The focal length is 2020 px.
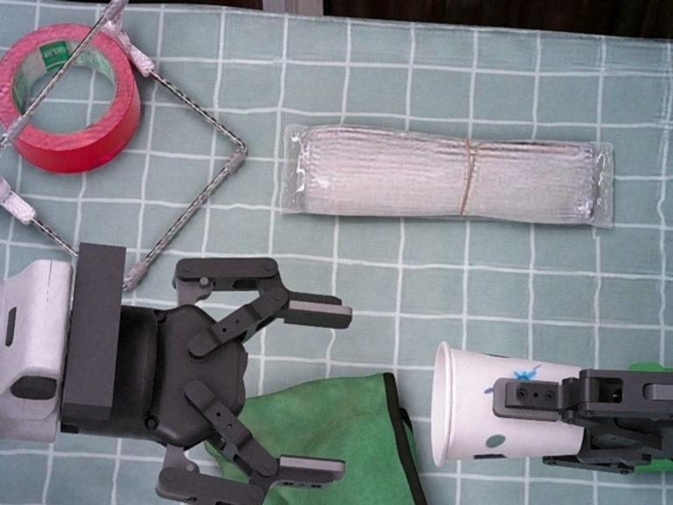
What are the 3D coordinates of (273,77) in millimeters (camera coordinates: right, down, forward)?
(-48, -133, 1533)

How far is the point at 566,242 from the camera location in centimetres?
148.2

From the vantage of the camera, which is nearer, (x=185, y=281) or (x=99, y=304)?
(x=99, y=304)

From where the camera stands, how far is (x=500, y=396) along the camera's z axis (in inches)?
45.71

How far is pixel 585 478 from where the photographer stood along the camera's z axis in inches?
55.85

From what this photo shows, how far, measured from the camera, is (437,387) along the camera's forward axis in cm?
122.5

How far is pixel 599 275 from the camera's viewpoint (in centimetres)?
147.2

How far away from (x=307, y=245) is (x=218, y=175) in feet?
0.28

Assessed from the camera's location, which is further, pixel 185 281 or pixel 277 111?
pixel 277 111

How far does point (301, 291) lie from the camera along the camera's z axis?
1471 millimetres

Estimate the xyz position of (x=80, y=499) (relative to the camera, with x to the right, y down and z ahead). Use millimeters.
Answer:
(-180, 173, 1418)

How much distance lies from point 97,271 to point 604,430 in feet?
1.01

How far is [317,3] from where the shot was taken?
183.3 centimetres

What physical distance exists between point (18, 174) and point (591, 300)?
434mm

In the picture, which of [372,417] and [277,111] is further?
[277,111]

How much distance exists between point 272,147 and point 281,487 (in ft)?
0.92

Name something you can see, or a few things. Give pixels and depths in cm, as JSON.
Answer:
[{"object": "red tape roll", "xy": [103, 56], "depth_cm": 149.4}, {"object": "silver metal frame stand", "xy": [141, 63], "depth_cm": 150.9}]

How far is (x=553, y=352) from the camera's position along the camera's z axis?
57.16 inches
